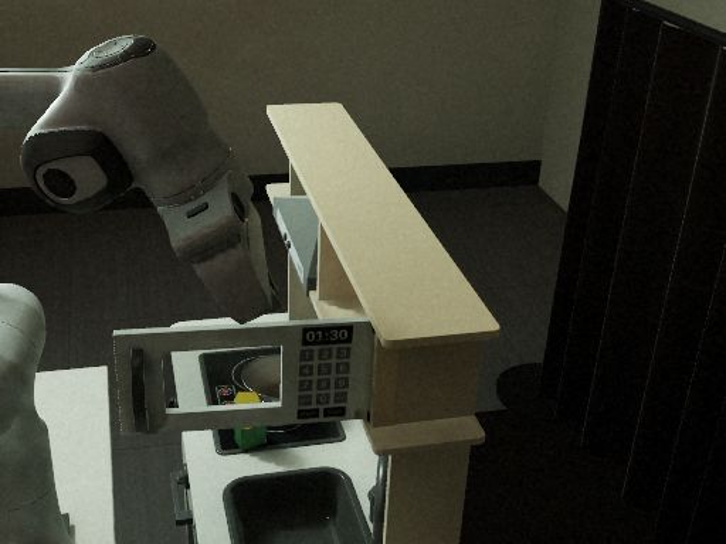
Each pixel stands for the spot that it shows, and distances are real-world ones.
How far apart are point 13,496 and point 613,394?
1.43 metres

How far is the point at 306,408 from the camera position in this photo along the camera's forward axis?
105.0 cm

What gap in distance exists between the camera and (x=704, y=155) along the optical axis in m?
1.82

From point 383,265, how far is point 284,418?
0.657 feet

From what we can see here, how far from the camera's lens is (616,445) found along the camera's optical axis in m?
2.30

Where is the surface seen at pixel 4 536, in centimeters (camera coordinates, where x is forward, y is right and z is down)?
(126.1, -45.5, 33.6)

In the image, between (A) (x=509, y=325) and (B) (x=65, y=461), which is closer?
(B) (x=65, y=461)

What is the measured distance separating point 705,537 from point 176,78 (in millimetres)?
1542

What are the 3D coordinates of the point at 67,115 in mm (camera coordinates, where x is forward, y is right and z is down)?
(862, -257, -136)

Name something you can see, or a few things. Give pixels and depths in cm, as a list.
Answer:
- microwave door [339, 366]: 103.2 cm

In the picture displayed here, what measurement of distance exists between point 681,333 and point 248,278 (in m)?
1.33

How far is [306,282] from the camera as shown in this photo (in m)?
1.31

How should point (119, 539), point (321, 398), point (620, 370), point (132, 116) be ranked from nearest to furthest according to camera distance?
point (132, 116) < point (321, 398) < point (119, 539) < point (620, 370)

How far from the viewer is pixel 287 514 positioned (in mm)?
1395

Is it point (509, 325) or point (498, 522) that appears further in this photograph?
point (509, 325)

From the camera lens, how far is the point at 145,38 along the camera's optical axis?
33.77 inches

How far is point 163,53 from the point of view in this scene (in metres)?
0.85

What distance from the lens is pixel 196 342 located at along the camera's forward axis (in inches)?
38.89
